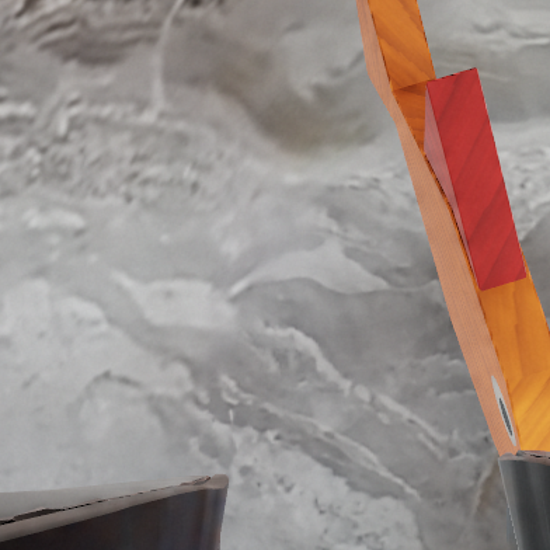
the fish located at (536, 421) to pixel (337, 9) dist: 16.0 cm
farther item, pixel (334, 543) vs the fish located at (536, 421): Pixel (334, 543)
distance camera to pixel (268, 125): 26.9 cm
